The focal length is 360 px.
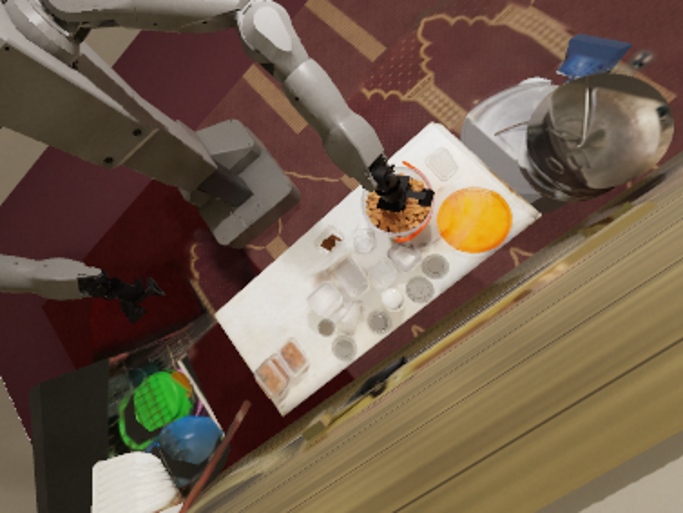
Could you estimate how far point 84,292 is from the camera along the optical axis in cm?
97.6

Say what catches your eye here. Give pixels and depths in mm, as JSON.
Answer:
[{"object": "orange round lid", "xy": [457, 225], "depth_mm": 1223}]

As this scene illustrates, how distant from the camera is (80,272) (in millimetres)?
927

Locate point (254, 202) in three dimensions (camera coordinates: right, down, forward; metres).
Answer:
(-0.461, -0.291, 1.840)

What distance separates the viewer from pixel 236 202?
5.878 ft

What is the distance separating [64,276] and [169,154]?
520 mm

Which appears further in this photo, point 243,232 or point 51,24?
point 243,232

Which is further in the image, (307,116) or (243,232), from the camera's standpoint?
(243,232)

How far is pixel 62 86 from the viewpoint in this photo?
680 mm

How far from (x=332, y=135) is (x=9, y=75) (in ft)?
2.239

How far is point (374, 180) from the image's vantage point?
2.873ft

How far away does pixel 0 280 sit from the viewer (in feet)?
2.789

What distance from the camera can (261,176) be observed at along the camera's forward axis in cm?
184.6

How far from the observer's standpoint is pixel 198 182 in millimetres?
1405

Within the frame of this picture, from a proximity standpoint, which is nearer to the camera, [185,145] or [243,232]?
[185,145]

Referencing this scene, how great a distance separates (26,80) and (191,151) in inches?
23.99

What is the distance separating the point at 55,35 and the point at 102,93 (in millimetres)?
154

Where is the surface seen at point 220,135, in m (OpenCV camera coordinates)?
(-0.614, -0.618, 1.717)
